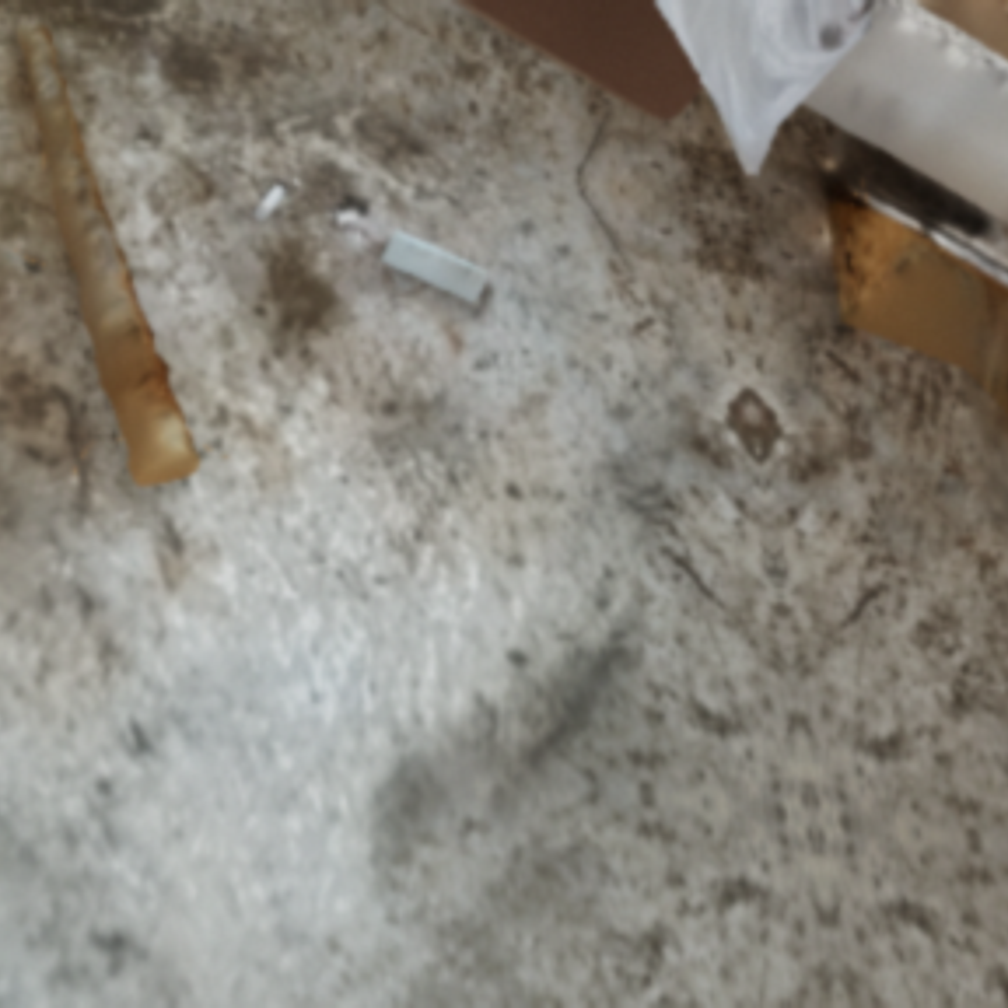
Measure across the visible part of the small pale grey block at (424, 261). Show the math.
Real size ≈ 5.4 cm
Opposite edges: (389, 245), (482, 288)
Size in pixels = √((482 − 389)² + (288 − 245)²) = 102 px
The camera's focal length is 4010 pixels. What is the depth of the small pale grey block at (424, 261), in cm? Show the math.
Depth = focal length × real size / size in pixels = 4010 × 5.4 / 102 = 212.3 cm
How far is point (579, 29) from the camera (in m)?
2.179
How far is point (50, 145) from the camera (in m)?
2.009
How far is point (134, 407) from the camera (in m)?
1.933
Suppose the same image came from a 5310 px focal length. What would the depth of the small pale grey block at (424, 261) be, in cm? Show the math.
Depth = focal length × real size / size in pixels = 5310 × 5.4 / 102 = 281.1 cm
